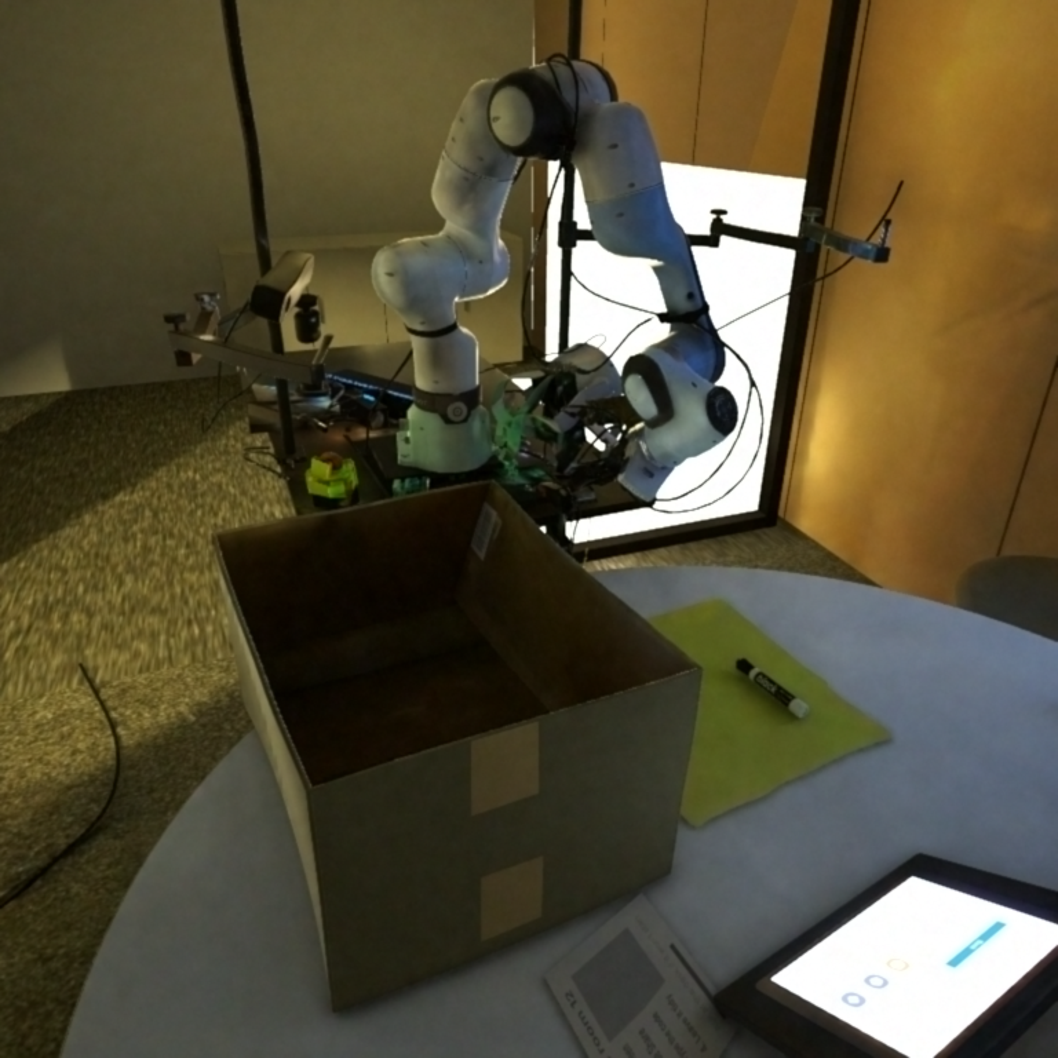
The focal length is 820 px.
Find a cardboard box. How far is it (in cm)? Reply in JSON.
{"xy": [503, 768], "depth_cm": 67.7}
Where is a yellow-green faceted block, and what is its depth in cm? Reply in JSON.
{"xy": [321, 478], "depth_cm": 136.8}
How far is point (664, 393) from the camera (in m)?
1.17
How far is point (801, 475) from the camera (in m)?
3.02
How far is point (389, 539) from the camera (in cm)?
105.5
